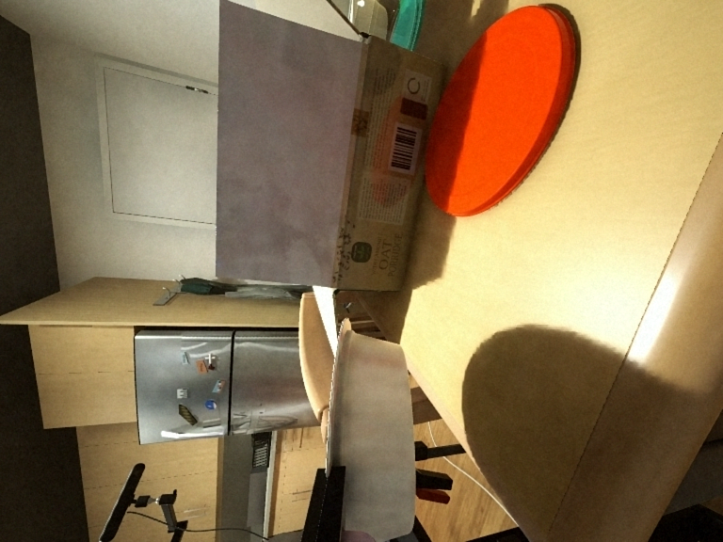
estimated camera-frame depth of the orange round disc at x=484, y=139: 219 mm
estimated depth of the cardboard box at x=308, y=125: 275 mm
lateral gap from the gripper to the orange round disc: 115 mm to the right
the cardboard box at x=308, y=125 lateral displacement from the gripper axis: 43 mm to the left
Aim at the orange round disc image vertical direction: up
